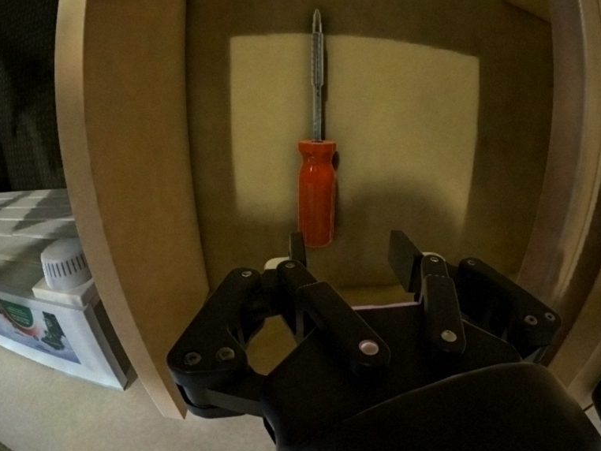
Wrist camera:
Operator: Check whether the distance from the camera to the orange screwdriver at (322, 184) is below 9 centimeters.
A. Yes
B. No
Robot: B
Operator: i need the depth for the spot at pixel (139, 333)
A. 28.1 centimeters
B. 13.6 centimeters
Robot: B
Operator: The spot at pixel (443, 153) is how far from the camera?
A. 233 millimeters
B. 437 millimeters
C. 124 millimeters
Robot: A
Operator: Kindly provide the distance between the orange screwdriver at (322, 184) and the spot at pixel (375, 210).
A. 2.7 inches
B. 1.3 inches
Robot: A
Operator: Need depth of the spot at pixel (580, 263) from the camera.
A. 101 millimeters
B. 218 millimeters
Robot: A
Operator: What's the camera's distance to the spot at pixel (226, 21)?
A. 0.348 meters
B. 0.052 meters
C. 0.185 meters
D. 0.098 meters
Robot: C
